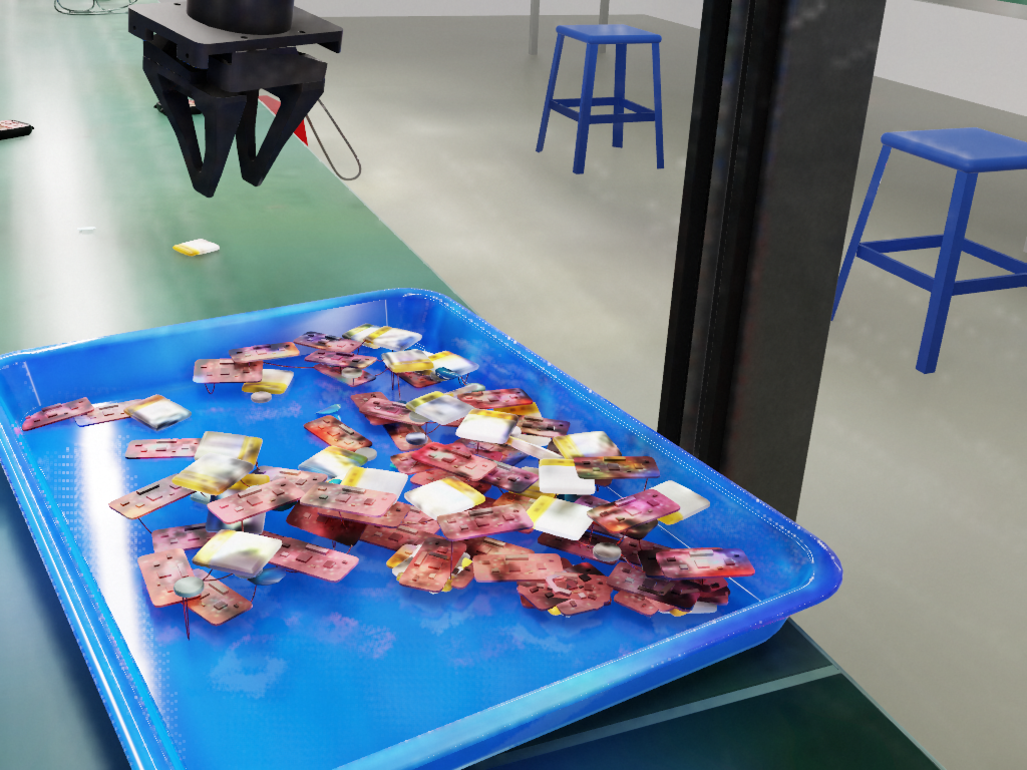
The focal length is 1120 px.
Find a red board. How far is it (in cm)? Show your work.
Position in the image: (729, 564)
Opposite edges: (660, 566), (749, 561)
Span in the image = sqrt((749 - 660)**2 + (566 - 561)**2) = 89 px
Real span ~ 3.3 cm
Depth = focal length * real span / span in the image = 1120 * 3.3 / 89 = 41.5 cm
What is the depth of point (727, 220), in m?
0.96
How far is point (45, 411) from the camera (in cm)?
52.9
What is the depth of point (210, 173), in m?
0.64
